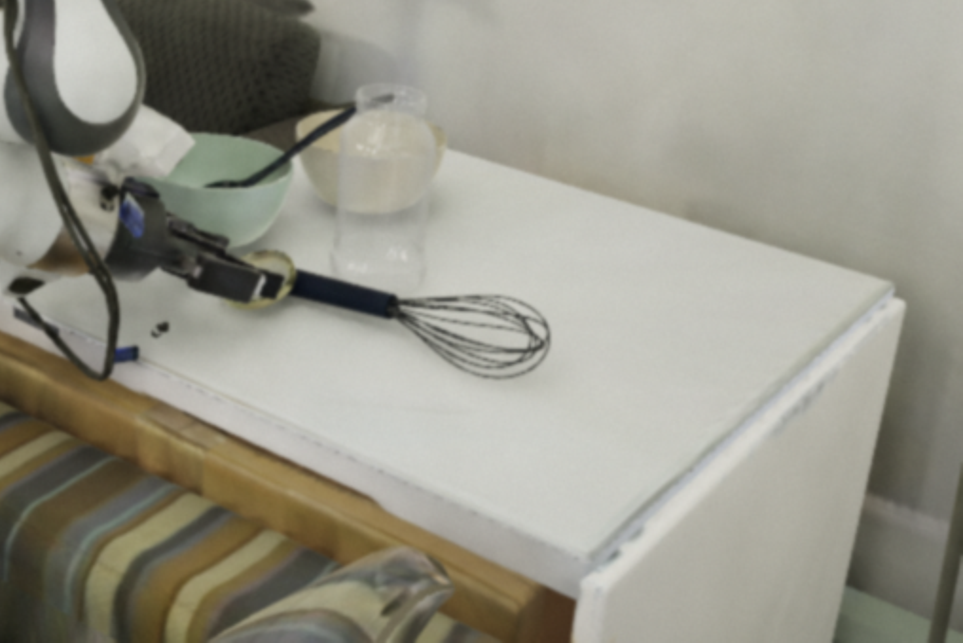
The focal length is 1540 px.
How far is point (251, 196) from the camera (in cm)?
134.6
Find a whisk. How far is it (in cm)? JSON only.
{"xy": [340, 291], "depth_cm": 127.4}
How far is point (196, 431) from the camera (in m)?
1.160
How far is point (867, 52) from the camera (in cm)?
161.5
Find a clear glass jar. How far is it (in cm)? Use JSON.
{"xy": [391, 137], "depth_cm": 127.9}
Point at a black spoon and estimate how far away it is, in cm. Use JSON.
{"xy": [290, 154], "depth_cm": 141.6}
